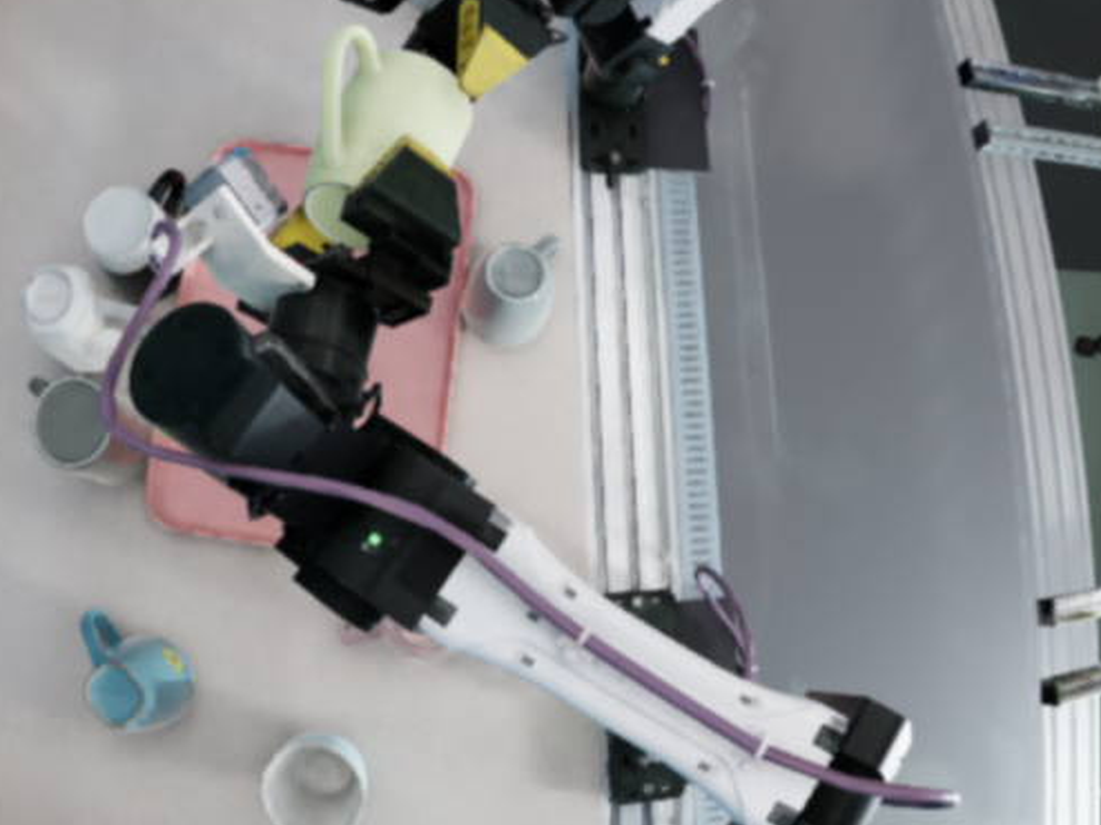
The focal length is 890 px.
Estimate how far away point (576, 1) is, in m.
0.632
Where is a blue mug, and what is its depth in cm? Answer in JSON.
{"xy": [154, 685], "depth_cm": 59.4}
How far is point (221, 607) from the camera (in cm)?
70.1
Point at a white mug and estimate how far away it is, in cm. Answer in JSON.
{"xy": [79, 297], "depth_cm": 63.7}
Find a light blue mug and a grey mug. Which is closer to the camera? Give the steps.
Light blue mug: at (313, 803), depth ≈ 64.9 cm
Grey mug: at (504, 308), depth ≈ 73.6 cm
Comparison: 64.9 < 73.6
Closer: light blue mug
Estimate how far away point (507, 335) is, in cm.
78.1
